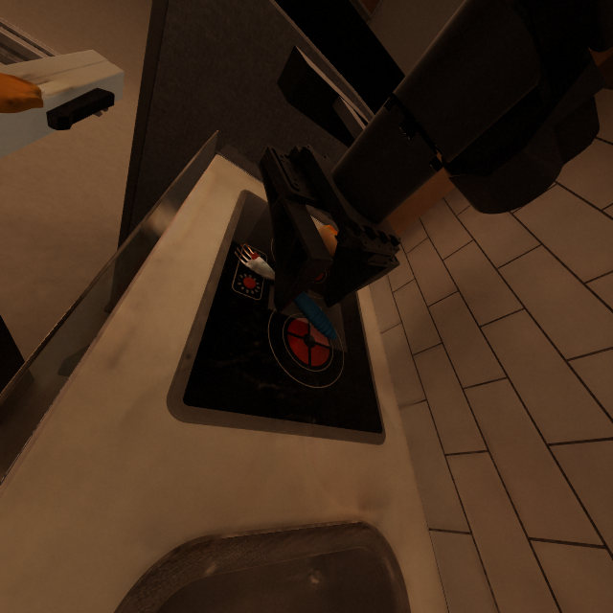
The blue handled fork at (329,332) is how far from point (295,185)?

13.6 centimeters

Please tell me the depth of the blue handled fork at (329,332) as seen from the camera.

23.3 centimeters

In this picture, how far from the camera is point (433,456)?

21.6 centimeters

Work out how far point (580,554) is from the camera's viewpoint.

13.6 centimeters

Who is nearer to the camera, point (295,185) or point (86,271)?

point (295,185)

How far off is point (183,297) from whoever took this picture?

17.5 centimeters

